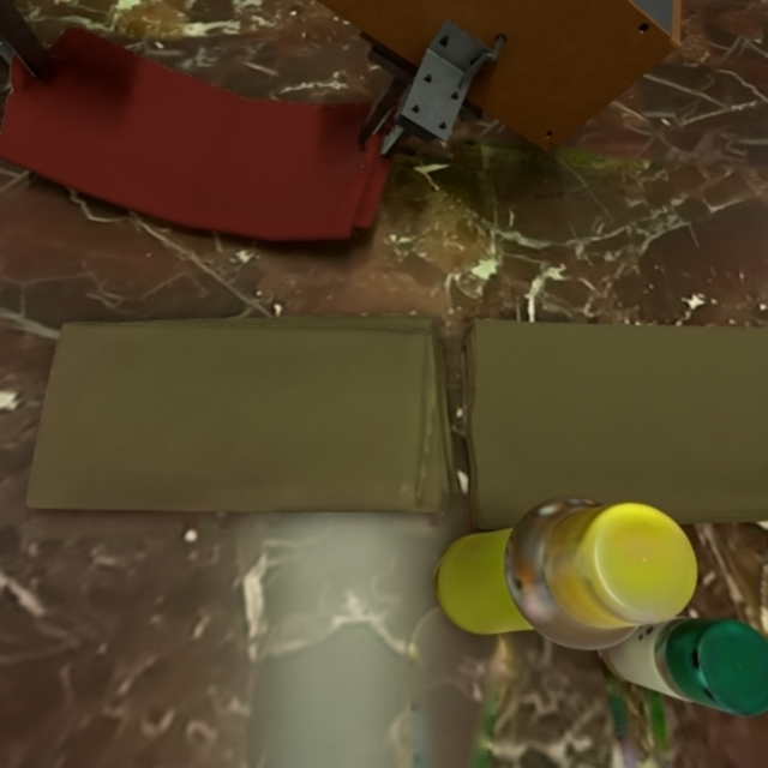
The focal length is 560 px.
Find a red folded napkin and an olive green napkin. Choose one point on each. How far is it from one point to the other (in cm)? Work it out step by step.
Red folded napkin: pixel (247, 162), depth ≈ 40.5 cm
Olive green napkin: pixel (389, 319), depth ≈ 38.0 cm
Difference in the image plane ≈ 15.4 cm
Depth difference = 40.5 - 38.0 = 2.5 cm
Straight-line distance = √(difference in the image plane² + depth difference²) = √(15.4² + 2.5²) = 15.6 cm
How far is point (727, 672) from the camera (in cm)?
22.9
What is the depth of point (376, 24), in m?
0.271
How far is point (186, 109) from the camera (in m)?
0.416
